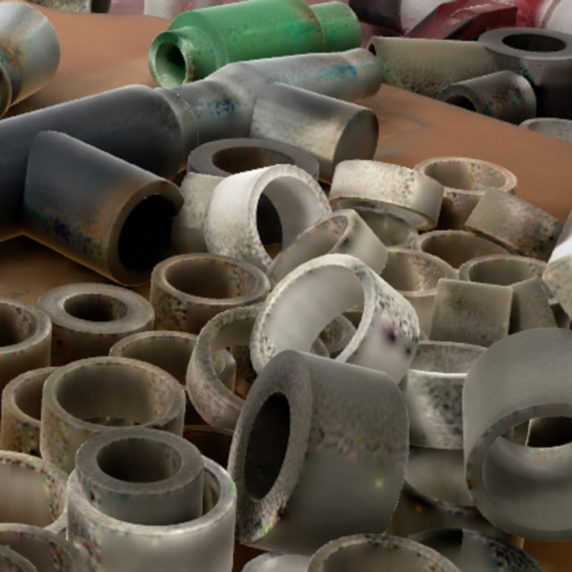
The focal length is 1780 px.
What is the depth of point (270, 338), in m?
0.316
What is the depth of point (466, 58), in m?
0.535
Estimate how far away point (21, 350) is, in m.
0.330
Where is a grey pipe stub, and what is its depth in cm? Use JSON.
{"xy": [550, 381], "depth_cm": 27.6}
